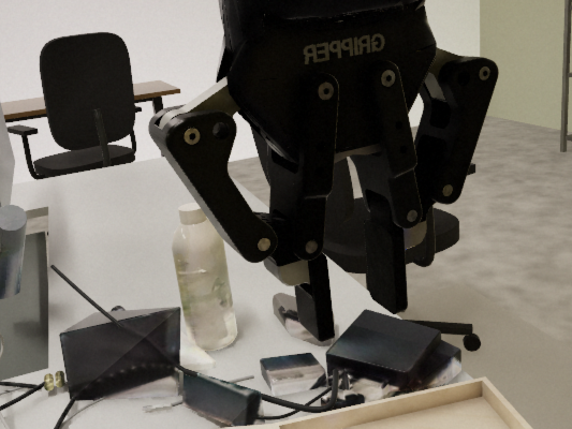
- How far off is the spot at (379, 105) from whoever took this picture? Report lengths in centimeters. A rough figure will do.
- 23 cm
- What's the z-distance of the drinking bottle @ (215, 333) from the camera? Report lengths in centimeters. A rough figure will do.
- 89 cm
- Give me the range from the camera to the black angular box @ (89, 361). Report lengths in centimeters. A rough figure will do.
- 83 cm
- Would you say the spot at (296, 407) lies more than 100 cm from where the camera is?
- no
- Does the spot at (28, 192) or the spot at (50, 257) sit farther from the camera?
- the spot at (28, 192)
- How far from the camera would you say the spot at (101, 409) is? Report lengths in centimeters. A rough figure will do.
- 80 cm
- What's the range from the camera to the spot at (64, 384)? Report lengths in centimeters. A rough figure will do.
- 86 cm
